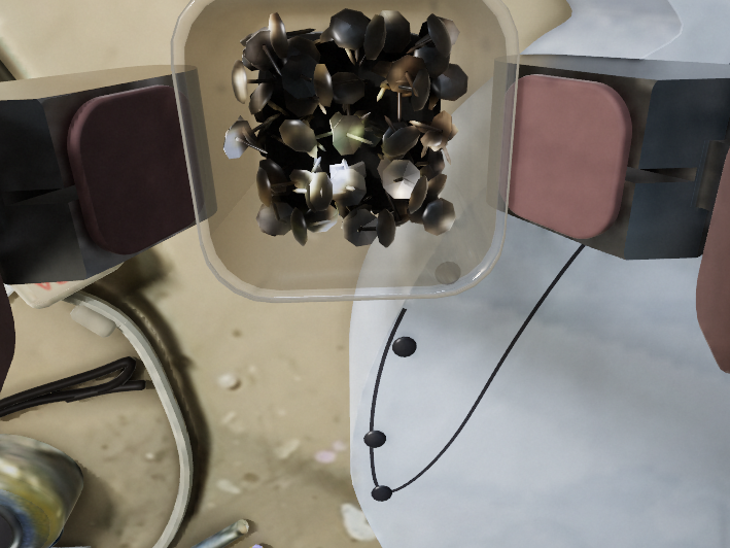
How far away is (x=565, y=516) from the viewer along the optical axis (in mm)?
275

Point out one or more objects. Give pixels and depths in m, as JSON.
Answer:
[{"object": "pen", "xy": [234, 532], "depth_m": 0.397}, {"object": "power cord", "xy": [85, 298], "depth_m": 0.309}]

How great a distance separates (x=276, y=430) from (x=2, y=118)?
303mm

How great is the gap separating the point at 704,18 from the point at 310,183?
0.138 metres

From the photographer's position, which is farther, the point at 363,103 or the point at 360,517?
the point at 360,517

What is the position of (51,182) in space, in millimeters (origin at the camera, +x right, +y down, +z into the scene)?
(-54, -16, 101)

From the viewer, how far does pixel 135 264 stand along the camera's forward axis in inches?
12.51

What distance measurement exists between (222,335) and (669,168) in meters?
0.277

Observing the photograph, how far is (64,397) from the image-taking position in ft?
1.139

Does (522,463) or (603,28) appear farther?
(522,463)

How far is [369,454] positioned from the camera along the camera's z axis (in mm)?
254

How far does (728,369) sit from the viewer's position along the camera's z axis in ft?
0.238

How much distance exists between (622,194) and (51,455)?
37.7 centimetres

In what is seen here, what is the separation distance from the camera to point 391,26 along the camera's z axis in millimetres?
128

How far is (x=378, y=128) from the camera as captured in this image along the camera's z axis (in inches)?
5.59

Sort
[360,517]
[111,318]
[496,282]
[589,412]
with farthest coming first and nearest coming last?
[360,517]
[111,318]
[589,412]
[496,282]

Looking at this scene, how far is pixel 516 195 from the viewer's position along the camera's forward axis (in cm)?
12.7

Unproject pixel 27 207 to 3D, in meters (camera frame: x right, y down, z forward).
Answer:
(-0.059, -0.012, 0.103)
